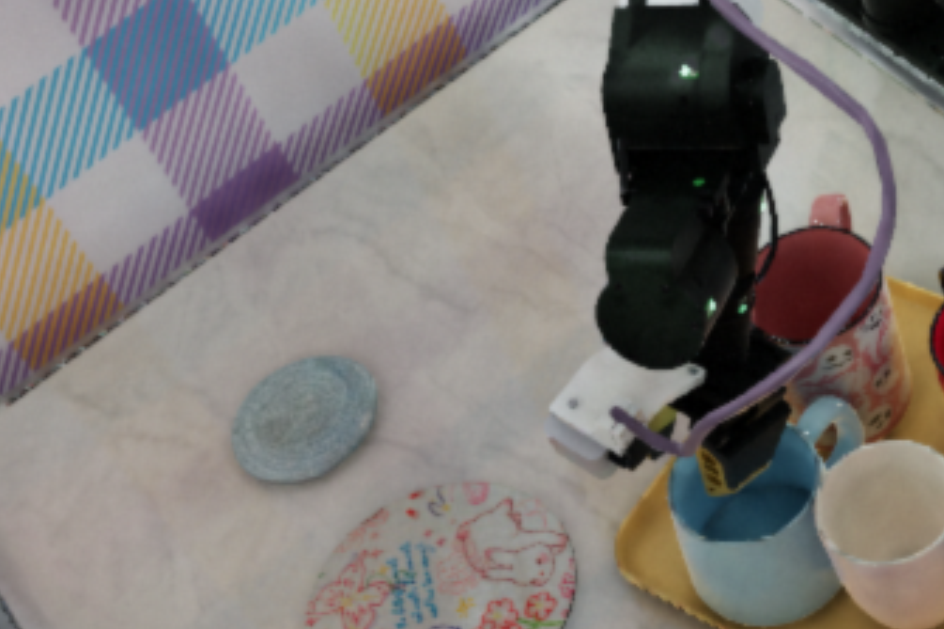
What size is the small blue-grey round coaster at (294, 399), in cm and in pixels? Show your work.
Actual span ~ 10.9 cm
Opposite edges: (249, 473), (359, 363)
Span in the image = sqrt((359 - 249)**2 + (473 - 363)**2) = 156 px
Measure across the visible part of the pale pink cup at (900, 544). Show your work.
Actual span ~ 10.8 cm
Opposite edges: (890, 627), (914, 443)
Span in the image = sqrt((914 - 890)**2 + (627 - 443)**2) = 186 px
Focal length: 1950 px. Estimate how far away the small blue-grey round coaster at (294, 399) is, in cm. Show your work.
Depth = focal length * actual span / span in the image = 1950 * 10.9 / 156 = 136.2 cm
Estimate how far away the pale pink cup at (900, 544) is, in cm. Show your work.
Depth = focal length * actual span / span in the image = 1950 * 10.8 / 186 = 113.2 cm
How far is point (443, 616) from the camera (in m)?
1.241
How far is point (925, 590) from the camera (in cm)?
107.3
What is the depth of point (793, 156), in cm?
137.7
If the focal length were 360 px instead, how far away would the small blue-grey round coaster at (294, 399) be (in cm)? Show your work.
Depth = focal length * actual span / span in the image = 360 * 10.9 / 156 = 25.2 cm
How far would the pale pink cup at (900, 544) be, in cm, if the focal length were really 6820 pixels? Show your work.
Depth = focal length * actual span / span in the image = 6820 * 10.8 / 186 = 396.0 cm
